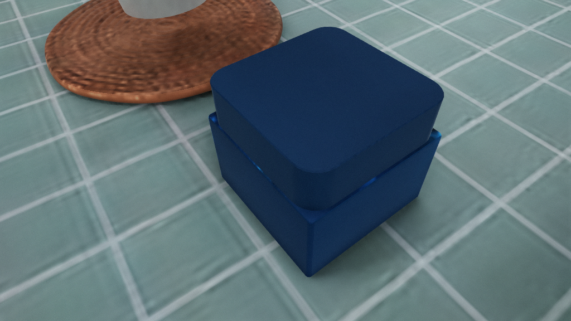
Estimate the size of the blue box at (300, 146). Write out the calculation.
Real size ≈ 8.2 cm
Endpoints: (237, 194), (407, 65)
Size in pixels = sqrt((407 - 237)^2 + (194 - 65)^2) = 213 px
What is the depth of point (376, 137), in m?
0.110
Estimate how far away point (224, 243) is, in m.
0.150
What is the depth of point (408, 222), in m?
0.155
